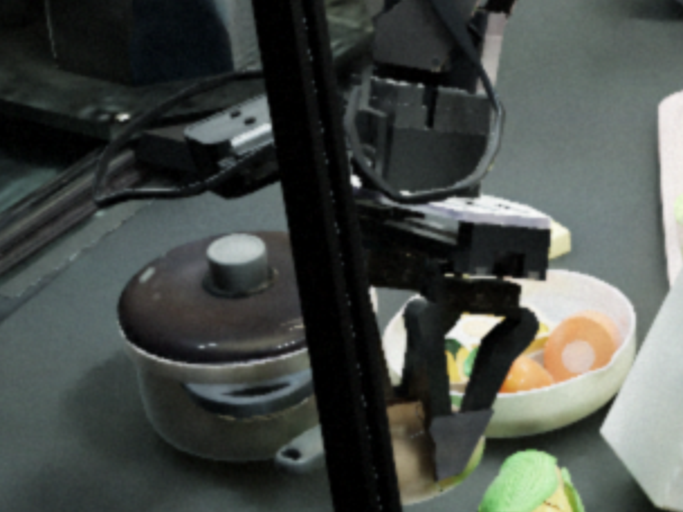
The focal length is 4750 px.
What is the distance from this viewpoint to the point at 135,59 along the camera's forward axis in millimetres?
2426

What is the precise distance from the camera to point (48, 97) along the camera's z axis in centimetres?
243.5

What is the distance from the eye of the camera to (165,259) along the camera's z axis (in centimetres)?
219.4

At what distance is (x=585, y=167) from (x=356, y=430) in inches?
20.76

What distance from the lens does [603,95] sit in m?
2.44

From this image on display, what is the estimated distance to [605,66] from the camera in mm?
2466

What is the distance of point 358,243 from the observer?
1.84 m

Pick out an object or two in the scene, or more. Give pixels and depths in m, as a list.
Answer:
- cookware (198,302): 2.154 m

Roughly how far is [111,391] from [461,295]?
1.025 feet

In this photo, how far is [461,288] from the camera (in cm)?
196.9

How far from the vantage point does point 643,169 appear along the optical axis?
236.0 centimetres

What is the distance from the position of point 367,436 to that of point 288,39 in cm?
17.7

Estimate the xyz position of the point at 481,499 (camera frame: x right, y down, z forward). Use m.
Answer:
(0.062, 0.108, 2.105)

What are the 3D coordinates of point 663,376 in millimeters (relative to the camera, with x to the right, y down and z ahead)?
(140, 52, 2059)

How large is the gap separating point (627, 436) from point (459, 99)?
7.09 inches
